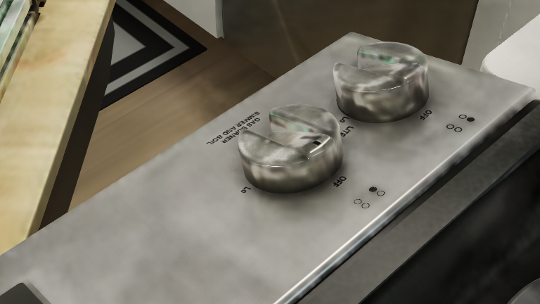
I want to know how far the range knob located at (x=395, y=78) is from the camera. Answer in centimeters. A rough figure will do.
37

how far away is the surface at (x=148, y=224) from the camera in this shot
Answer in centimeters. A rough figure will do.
35

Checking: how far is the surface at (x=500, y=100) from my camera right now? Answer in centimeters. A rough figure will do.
38

